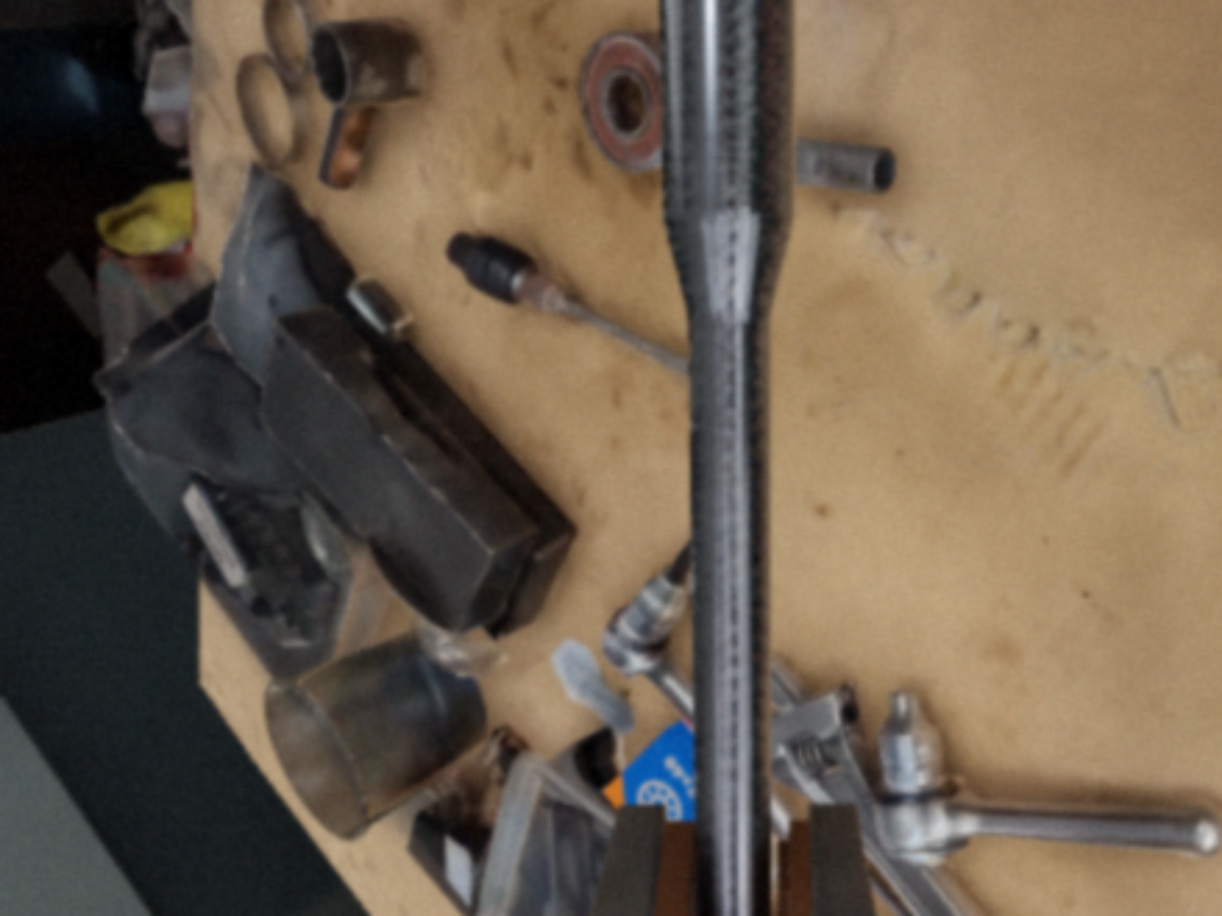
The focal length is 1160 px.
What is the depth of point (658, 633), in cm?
42.6
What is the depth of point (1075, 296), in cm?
28.4
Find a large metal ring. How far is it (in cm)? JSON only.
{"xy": [288, 87], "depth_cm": 47.5}
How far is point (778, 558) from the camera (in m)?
0.39
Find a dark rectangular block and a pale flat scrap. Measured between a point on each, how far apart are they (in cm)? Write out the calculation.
Dark rectangular block: pixel (494, 552), depth ≈ 42.2 cm
Pale flat scrap: pixel (597, 691), depth ≈ 48.7 cm
Difference across the image ≈ 6.6 cm
Depth difference = 48.7 - 42.2 = 6.5 cm
Total distance = sqrt(difference across the image^2 + depth difference^2) = sqrt(6.6^2 + 6.5^2) = 9.3 cm
